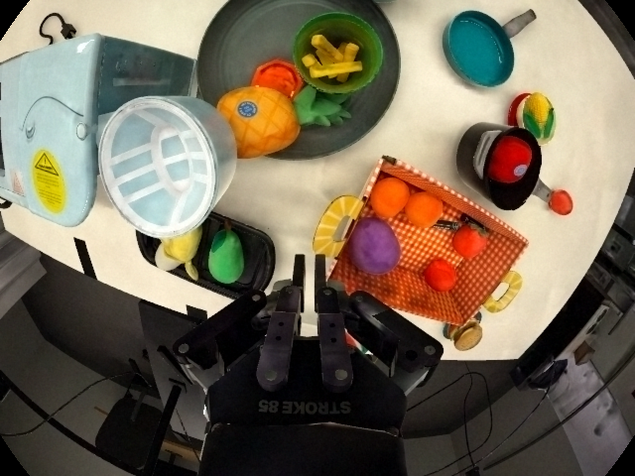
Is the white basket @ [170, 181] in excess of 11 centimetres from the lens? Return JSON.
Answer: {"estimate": true}
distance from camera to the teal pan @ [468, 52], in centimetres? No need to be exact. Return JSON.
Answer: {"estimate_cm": 25}
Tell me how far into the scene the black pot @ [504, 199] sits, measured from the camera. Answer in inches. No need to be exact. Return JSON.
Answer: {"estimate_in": 12}
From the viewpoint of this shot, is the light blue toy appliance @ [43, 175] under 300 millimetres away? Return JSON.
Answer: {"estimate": true}
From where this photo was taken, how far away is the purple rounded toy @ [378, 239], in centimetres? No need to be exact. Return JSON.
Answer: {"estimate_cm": 33}
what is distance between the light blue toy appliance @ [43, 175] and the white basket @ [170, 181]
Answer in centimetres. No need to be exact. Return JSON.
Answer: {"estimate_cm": 14}
